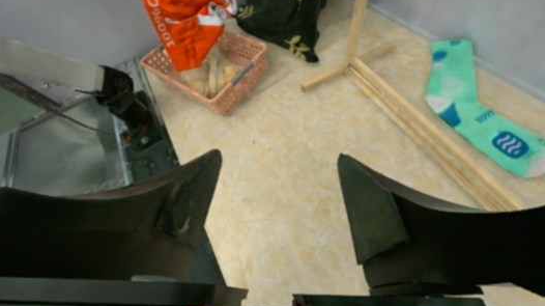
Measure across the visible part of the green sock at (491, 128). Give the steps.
True span ~ 34.6 cm
Edges: (431, 48), (528, 178)
Apparent span = sqrt((528 - 431)**2 + (178 - 48)**2) = 162 px
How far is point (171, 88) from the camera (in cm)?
59.4
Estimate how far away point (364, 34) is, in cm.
59.9
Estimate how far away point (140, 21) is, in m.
0.656
